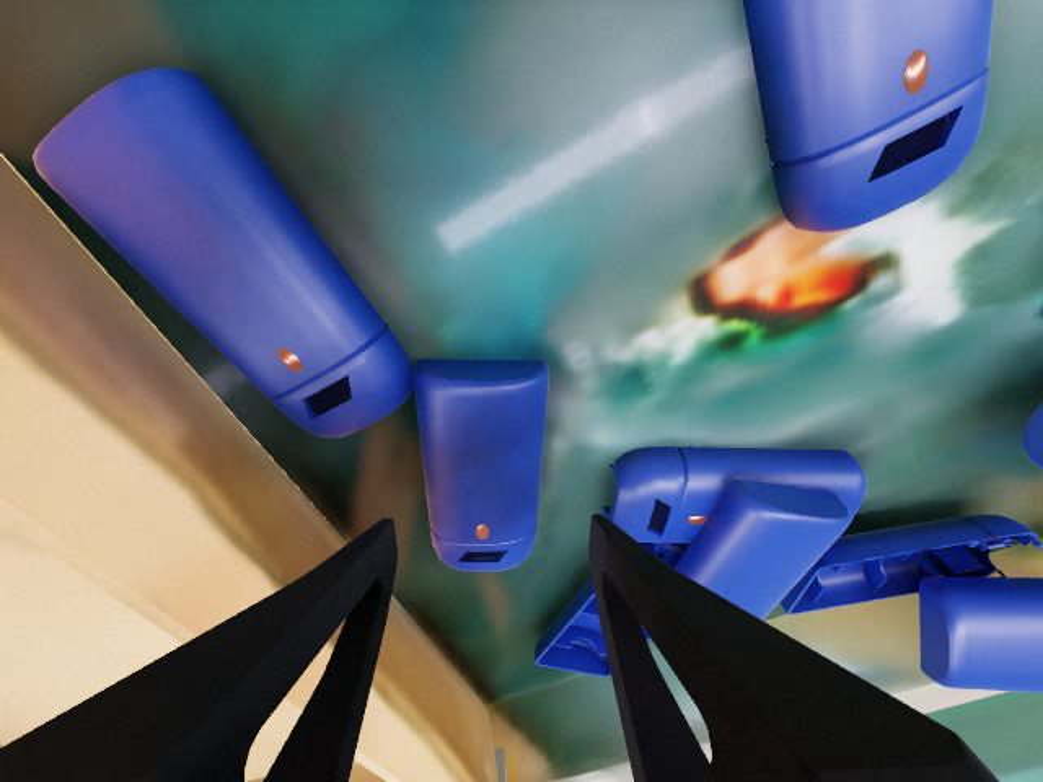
Query: Edge to edge, how wide is the blue cover at 491,450? Give it in centimetres.
Result: 4.0 centimeters
Query: How far back from the lens is the blue cover at 491,450? Give it in centimetres.
Result: 12.6 centimeters
